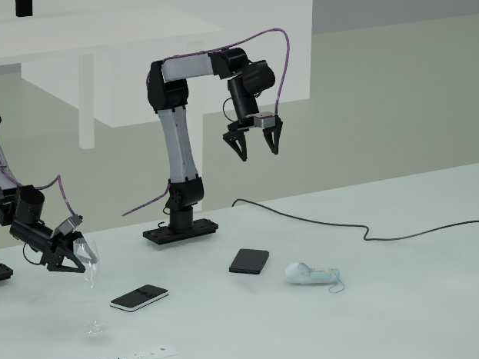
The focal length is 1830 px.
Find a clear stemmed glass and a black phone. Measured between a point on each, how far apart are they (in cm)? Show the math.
Clear stemmed glass: at (87, 246), depth ≈ 412.2 cm
Black phone: at (137, 301), depth ≈ 441.8 cm
Gap across the image ≈ 16.8 cm
Depth gap = 441.8 - 412.2 = 29.6 cm
Distance = √(gap across the image² + depth gap²) = √(16.8² + 29.6²) = 34.0 cm
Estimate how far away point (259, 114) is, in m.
4.504
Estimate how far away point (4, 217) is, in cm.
419.3
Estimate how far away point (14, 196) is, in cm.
417.2
